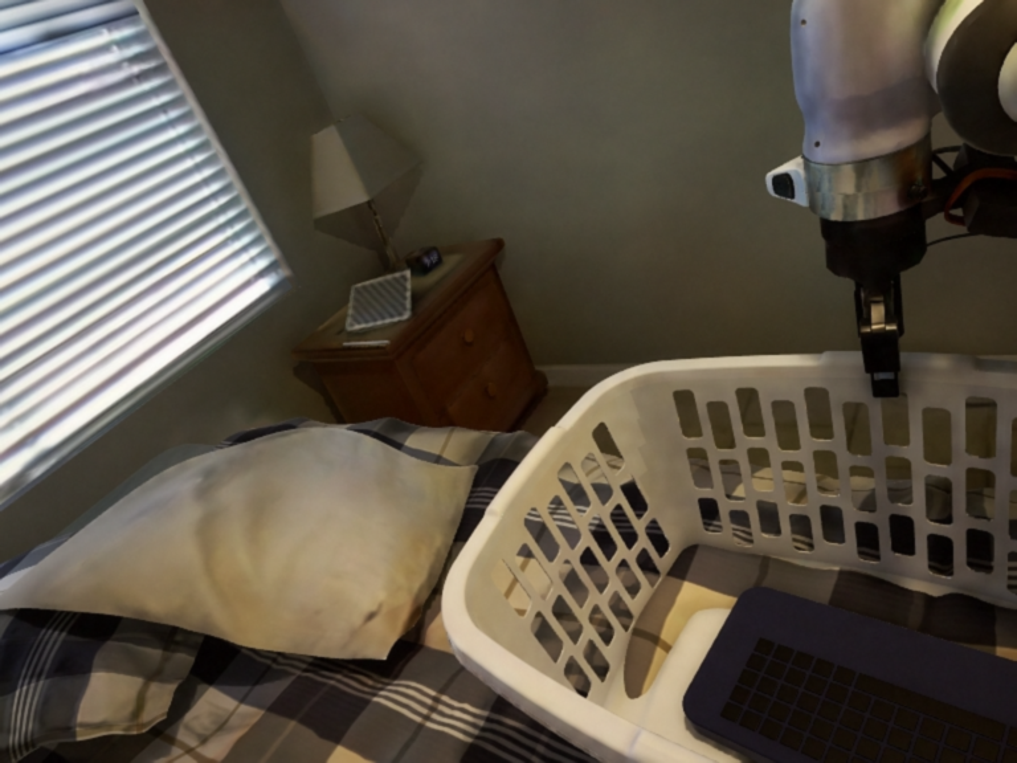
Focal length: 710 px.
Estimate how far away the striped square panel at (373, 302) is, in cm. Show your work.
Actual size ≈ 19.2 cm
Edges: (348, 309), (410, 293)
Size in the image = sqrt((410 - 348)^2 + (309 - 293)^2) = 64 px
Depth = focal length * actual size / size in the image = 710 * 19.2 / 64 = 213.0 cm
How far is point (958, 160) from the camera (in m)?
0.58
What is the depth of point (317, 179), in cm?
222.1
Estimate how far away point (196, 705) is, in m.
0.98
